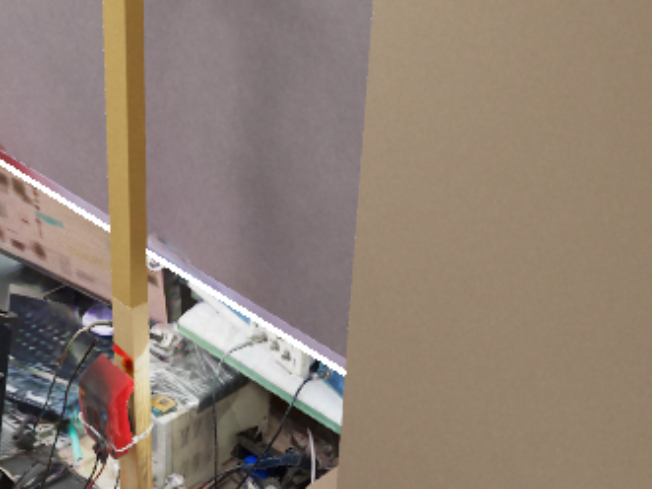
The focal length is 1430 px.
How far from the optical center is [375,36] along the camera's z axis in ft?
3.80

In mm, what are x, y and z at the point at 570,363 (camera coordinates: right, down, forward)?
(196, 96, 1138)

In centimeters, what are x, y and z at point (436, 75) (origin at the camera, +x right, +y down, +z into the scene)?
(8.7, -13.3, 112.6)

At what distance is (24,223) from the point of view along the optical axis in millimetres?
2755

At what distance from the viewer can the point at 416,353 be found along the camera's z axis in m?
1.26

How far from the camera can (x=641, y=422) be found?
1108mm

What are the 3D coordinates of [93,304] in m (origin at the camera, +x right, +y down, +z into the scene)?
(-0.454, 0.118, 2.855)

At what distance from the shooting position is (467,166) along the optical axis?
1.14 meters

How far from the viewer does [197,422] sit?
7.965ft

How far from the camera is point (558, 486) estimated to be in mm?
1199

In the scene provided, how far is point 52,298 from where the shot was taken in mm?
2936

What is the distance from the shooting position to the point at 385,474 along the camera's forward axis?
135.9 cm
